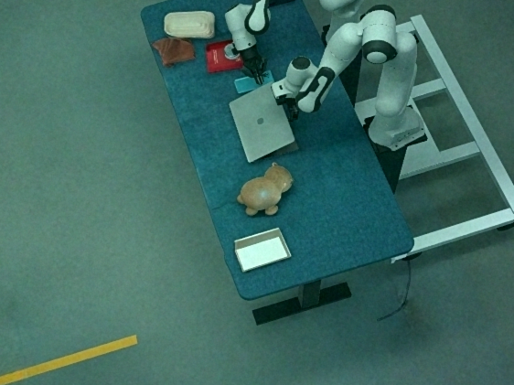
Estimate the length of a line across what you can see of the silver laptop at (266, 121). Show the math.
True span ≈ 21.2 cm
Edge pixels: (238, 132), (286, 115)
Span in the image = √((286 − 238)² + (132 − 115)²) = 51 px
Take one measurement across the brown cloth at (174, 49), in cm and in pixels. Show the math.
True span ≈ 15.6 cm
Edge pixels: (160, 55), (192, 43)
Span in the image = √((192 − 160)² + (55 − 43)²) = 34 px
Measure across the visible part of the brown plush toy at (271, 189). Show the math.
True span ≈ 22.2 cm
Edge pixels: (246, 209), (290, 175)
Span in the image = √((290 − 246)² + (209 − 175)²) = 56 px
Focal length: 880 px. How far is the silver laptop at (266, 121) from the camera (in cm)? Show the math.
Depth = focal length × true span ÷ span in the image = 880 × 21.2 ÷ 51 = 365.8 cm
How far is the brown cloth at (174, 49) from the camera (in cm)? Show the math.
Depth = focal length × true span ÷ span in the image = 880 × 15.6 ÷ 34 = 403.8 cm
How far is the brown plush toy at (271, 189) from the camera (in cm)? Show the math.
Depth = focal length × true span ÷ span in the image = 880 × 22.2 ÷ 56 = 348.9 cm
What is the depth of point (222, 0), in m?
4.007
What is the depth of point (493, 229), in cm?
413.2
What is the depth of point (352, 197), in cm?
350.0
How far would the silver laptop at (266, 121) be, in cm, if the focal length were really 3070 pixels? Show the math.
Depth = focal length × true span ÷ span in the image = 3070 × 21.2 ÷ 51 = 1276.2 cm
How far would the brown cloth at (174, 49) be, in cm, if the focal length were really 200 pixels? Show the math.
Depth = focal length × true span ÷ span in the image = 200 × 15.6 ÷ 34 = 91.8 cm
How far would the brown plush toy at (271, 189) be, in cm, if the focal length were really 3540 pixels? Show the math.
Depth = focal length × true span ÷ span in the image = 3540 × 22.2 ÷ 56 = 1403.4 cm
